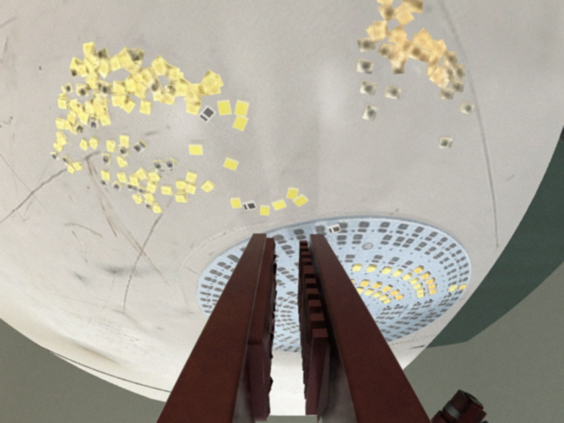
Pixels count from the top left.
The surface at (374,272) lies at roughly 102 millimetres from the camera.
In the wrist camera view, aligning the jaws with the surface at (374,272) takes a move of 35 millimetres to the right and 12 millimetres down.
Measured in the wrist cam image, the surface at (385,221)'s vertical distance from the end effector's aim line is 13 millimetres up.
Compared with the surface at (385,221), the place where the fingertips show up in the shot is lower.
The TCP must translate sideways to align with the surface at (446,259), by 66 millimetres to the right.
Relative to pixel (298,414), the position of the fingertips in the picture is higher.
